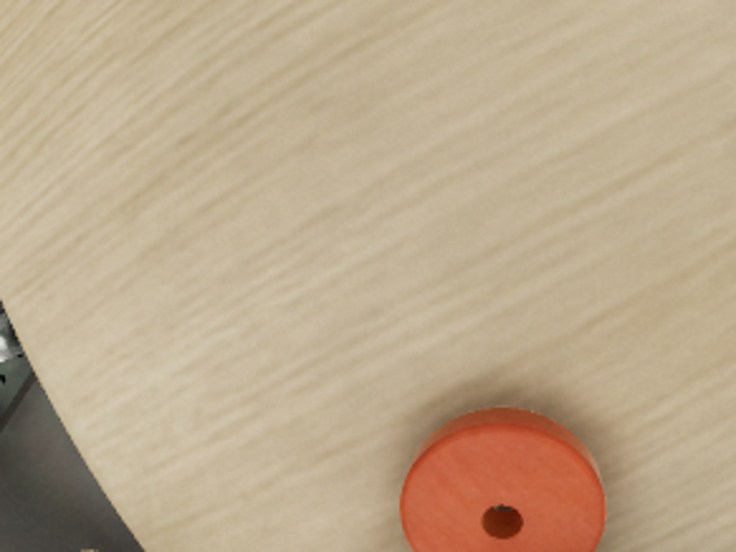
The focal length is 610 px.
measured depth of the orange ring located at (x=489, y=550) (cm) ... 10.0
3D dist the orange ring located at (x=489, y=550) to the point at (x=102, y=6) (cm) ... 13.1
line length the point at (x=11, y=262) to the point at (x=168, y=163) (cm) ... 5.2
